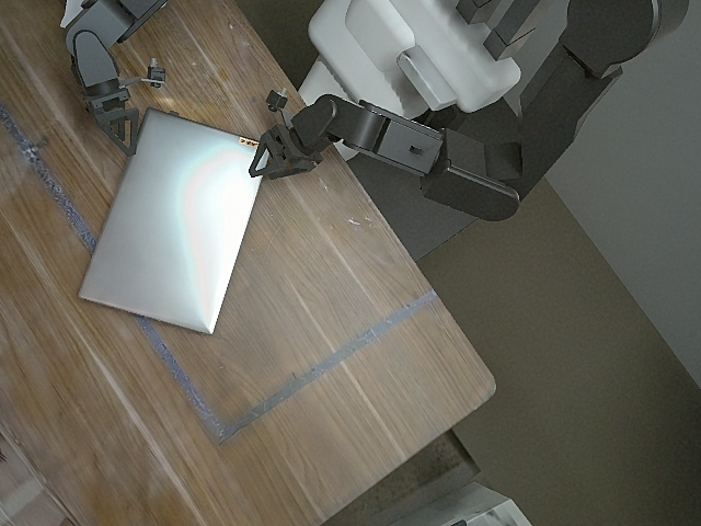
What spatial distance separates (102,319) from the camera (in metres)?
1.128

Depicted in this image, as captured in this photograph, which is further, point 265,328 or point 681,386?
point 681,386

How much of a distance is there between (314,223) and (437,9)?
0.499 metres

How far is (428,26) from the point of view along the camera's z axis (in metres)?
1.312

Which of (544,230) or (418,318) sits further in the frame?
(544,230)

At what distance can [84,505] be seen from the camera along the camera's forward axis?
1072mm

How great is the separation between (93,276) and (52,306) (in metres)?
0.088

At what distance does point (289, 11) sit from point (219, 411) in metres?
1.563

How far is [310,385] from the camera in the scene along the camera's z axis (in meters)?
1.157

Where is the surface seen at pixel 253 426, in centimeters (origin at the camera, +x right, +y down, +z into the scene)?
(-16.8, 28.4, 113.1)

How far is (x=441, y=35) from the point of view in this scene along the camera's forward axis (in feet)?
4.274

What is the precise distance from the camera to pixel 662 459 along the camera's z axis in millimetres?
2125

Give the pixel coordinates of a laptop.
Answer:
(184,185)

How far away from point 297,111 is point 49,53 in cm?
46.4

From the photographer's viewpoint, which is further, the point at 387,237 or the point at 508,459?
the point at 508,459

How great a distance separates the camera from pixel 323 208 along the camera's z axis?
1218 mm

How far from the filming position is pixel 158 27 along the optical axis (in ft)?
4.056

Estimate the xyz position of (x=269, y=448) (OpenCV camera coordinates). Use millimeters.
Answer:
(-139, 322, 1129)
